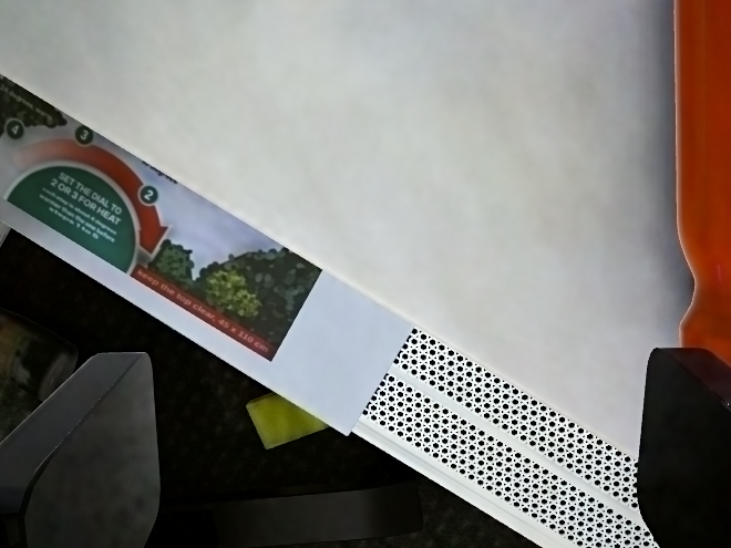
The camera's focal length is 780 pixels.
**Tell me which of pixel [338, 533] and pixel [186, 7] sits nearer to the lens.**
pixel [186, 7]

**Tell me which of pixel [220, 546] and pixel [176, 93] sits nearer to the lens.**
pixel [176, 93]

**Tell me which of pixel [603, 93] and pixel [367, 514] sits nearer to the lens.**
pixel [603, 93]

